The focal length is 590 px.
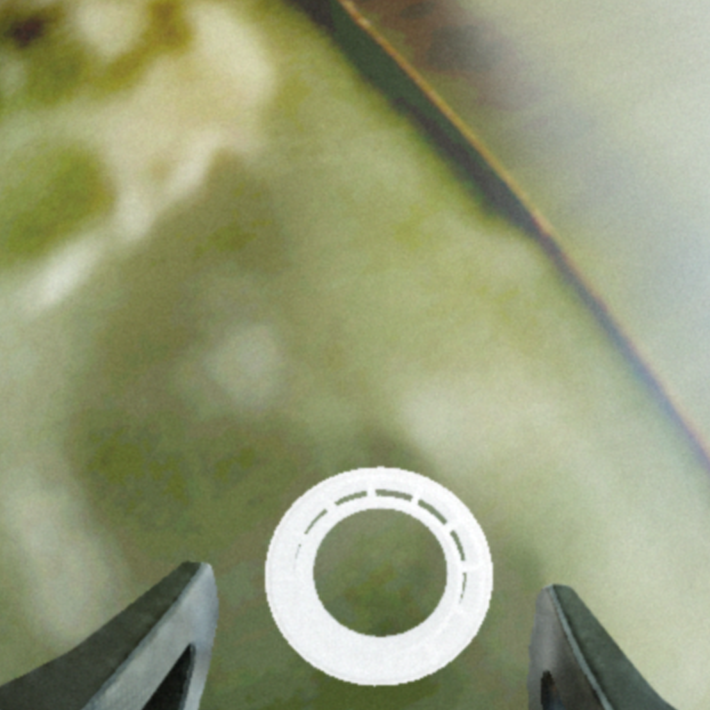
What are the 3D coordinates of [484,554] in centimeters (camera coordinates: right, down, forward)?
(2.1, 3.3, 9.0)

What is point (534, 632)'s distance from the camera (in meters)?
0.10

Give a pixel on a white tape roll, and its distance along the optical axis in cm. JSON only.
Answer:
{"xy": [369, 661], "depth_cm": 9.5}

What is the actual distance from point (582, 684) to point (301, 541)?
4.9cm

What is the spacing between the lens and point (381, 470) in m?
0.10

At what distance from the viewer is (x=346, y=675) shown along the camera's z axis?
0.279ft

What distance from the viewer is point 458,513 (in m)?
0.09

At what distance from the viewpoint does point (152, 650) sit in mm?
72

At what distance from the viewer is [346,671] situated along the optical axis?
0.280ft

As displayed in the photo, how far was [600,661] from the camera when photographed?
0.07m

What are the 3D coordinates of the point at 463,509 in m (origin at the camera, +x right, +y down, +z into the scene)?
(0.017, 0.026, 0.093)

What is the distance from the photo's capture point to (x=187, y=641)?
8.6 cm

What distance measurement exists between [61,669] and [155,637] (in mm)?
15
